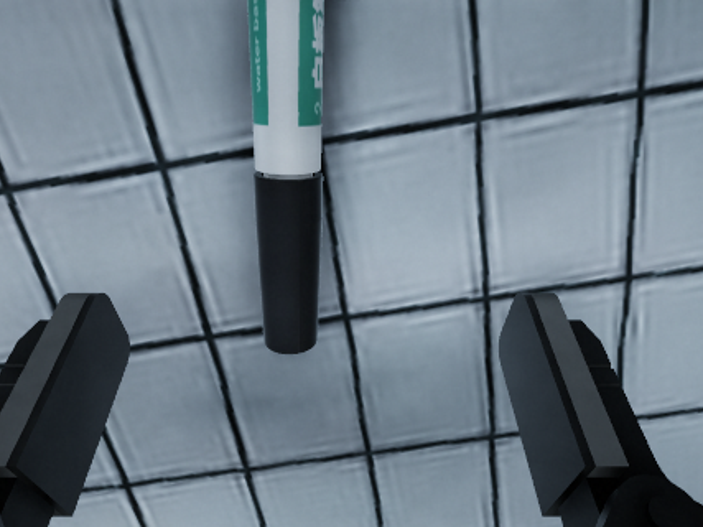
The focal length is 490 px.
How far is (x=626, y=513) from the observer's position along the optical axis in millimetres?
69

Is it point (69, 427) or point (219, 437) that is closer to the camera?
point (69, 427)

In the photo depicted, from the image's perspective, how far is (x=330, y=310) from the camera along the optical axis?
13.2 cm

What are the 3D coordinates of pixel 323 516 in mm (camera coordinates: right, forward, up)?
(-9, 159, -82)

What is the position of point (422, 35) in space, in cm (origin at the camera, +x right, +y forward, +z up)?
(1.6, 10.9, 5.1)

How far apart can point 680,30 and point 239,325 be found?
0.127 m

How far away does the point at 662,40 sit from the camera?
0.367 ft

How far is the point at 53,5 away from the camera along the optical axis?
10.3 cm

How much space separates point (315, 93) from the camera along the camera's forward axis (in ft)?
0.330

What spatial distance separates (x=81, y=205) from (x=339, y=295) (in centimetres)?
6.9

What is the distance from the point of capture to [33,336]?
0.306 feet

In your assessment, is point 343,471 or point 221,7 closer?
point 221,7

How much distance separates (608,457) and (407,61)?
87 mm

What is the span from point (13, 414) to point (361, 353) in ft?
0.272

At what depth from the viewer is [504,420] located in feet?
0.486

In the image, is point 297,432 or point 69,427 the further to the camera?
point 297,432

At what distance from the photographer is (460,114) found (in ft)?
0.379
